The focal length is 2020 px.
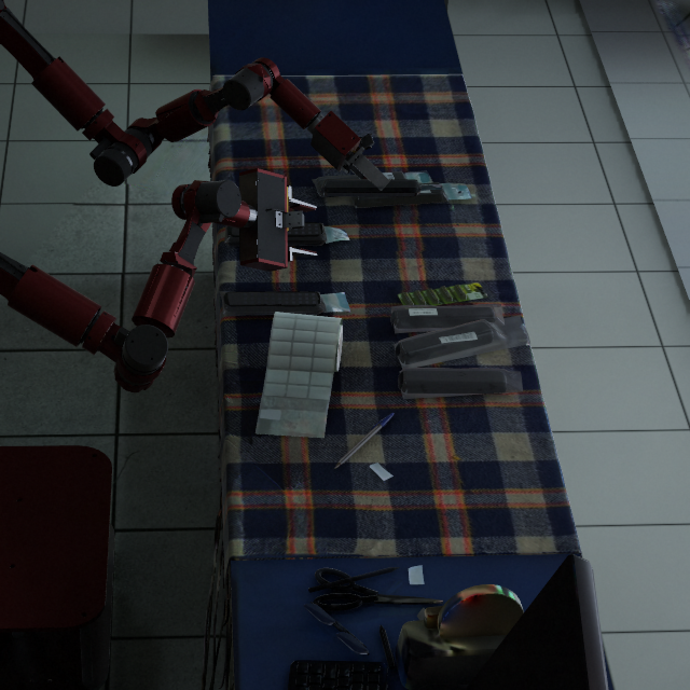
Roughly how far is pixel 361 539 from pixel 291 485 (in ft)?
0.522

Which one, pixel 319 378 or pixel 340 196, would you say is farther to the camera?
pixel 340 196

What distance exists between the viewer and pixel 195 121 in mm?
3673

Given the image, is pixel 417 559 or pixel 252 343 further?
pixel 252 343

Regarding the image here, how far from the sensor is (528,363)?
3341 millimetres

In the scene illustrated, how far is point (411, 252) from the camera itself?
360.0 cm

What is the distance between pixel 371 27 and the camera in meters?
4.319

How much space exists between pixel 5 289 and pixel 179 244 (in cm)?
30.0

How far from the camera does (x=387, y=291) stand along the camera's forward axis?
3.497 m

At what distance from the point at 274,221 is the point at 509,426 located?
0.541m

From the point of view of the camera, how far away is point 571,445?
4.793 m

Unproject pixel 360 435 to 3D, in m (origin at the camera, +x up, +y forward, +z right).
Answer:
(-0.141, 3.170, 0.025)

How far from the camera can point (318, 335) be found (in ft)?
10.678

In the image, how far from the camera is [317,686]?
2.703 m

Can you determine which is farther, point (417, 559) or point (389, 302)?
point (389, 302)

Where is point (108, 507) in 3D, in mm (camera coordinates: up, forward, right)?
(-323, 4012, -471)

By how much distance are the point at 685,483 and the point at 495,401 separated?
1559 mm
